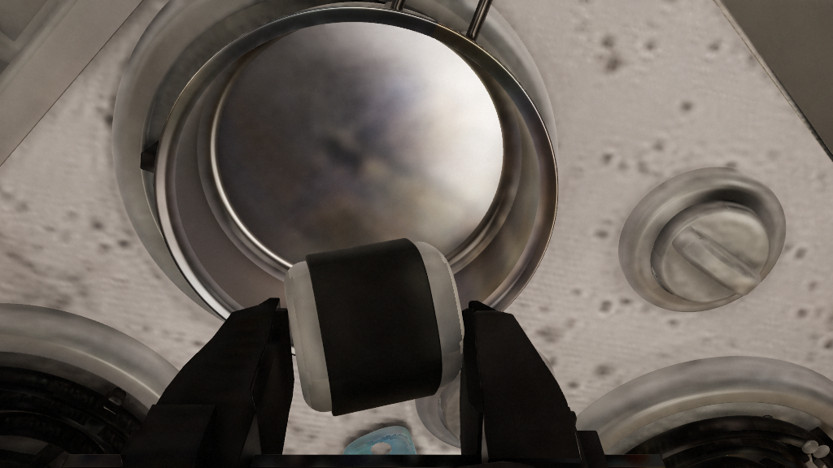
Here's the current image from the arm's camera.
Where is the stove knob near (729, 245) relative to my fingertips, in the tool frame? Right 10.7 cm, down 1.1 cm, forward 6.8 cm
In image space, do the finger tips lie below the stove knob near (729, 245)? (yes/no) Yes
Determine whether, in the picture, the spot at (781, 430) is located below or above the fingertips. Below
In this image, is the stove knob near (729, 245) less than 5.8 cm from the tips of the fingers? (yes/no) No
